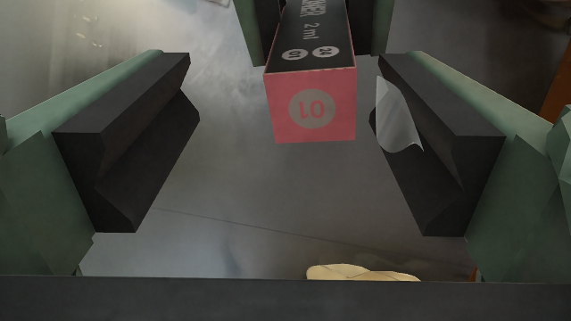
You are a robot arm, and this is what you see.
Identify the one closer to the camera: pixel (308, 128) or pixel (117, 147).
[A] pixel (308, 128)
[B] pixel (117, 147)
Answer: [B]
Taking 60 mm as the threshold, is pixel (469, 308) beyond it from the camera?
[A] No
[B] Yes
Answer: [A]
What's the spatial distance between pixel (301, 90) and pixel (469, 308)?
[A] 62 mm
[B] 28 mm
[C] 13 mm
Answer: [A]
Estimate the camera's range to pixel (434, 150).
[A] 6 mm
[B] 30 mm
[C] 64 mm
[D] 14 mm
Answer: [C]
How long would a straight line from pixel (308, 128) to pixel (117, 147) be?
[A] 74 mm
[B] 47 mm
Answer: [B]
